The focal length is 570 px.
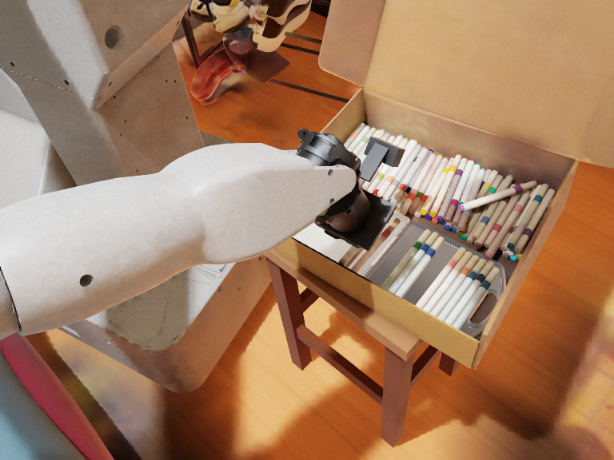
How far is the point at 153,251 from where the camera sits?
457 millimetres

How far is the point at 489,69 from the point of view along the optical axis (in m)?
0.803

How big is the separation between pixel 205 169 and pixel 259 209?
5.9cm

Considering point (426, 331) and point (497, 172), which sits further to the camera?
point (497, 172)

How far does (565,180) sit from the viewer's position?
744 millimetres

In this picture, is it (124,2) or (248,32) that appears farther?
(248,32)

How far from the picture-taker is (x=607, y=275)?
50.41 inches

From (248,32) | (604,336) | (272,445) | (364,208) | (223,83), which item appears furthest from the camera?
(223,83)

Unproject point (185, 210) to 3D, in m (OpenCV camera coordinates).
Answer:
(-0.102, -0.016, 0.476)

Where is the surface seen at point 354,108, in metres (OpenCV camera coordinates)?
(0.077, -0.198, 0.924)

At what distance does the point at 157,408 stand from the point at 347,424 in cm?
39.3

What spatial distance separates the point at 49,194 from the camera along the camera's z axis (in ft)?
1.468

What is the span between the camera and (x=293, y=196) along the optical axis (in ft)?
1.757

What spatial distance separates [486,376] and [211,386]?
56.9cm

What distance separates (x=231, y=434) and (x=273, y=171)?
78.3 centimetres

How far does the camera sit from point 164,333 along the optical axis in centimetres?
99.8

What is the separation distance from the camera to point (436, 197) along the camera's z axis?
839mm
